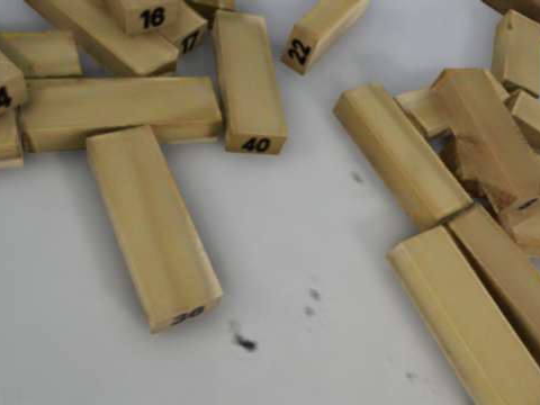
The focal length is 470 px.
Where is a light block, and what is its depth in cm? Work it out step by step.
Pixel: (147, 234)
Endpoints: (116, 237), (187, 211)
Apparent span = sqrt((187 - 116)^2 + (237 - 211)^2) = 76 px
Physical span ≈ 1.8 cm
Depth = focal length * physical span / apparent span = 470 * 1.8 / 76 = 11.1 cm
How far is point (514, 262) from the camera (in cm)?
13.5
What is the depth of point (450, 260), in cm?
12.9
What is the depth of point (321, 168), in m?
0.144
